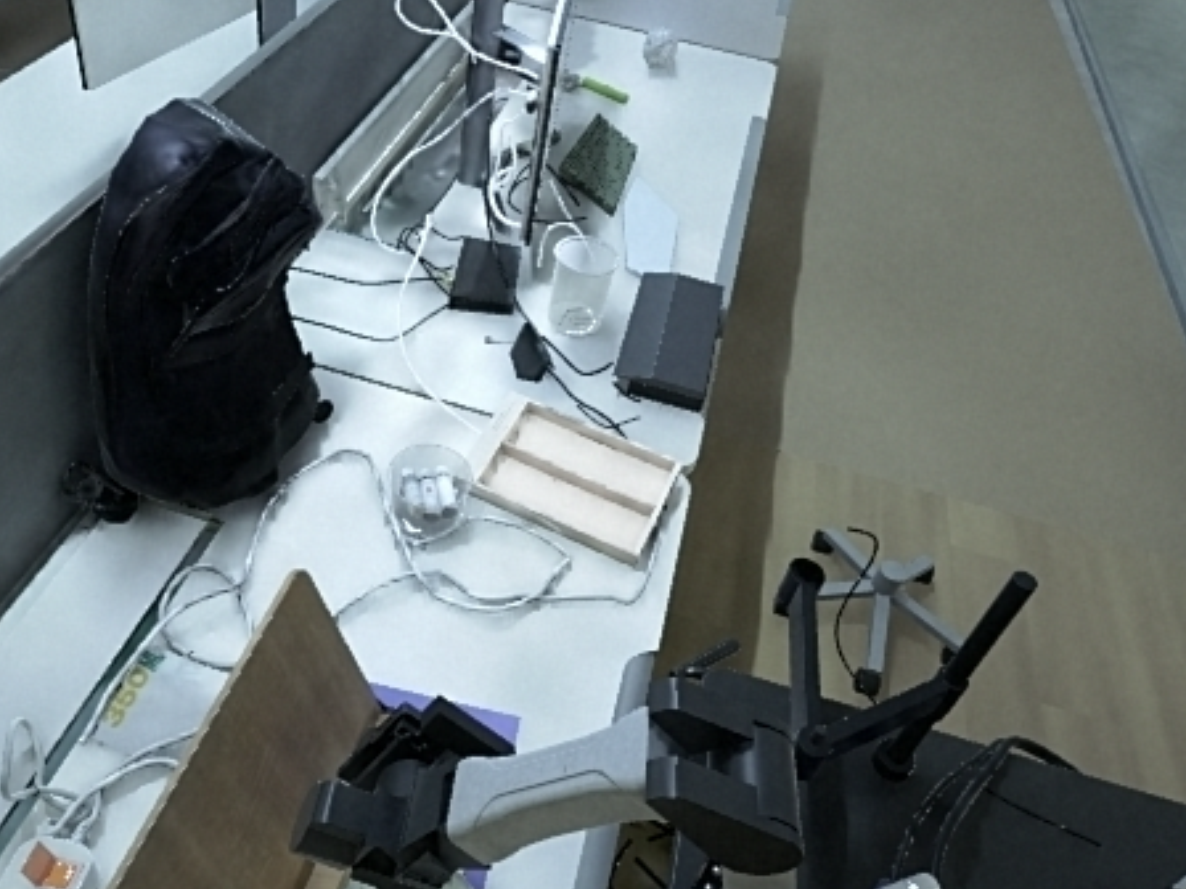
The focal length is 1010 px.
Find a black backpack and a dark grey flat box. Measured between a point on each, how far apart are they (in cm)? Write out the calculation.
Black backpack: pixel (194, 313), depth ≈ 114.2 cm
Dark grey flat box: pixel (665, 361), depth ≈ 162.8 cm
Gap across the image ≈ 60.5 cm
Depth gap = 162.8 − 114.2 = 48.6 cm
Straight-line distance = √(gap across the image² + depth gap²) = √(60.5² + 48.6²) = 77.6 cm
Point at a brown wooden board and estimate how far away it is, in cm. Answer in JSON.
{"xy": [205, 858], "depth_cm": 85.8}
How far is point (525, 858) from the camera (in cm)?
106.5
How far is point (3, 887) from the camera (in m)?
0.948
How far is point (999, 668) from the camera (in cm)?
220.1
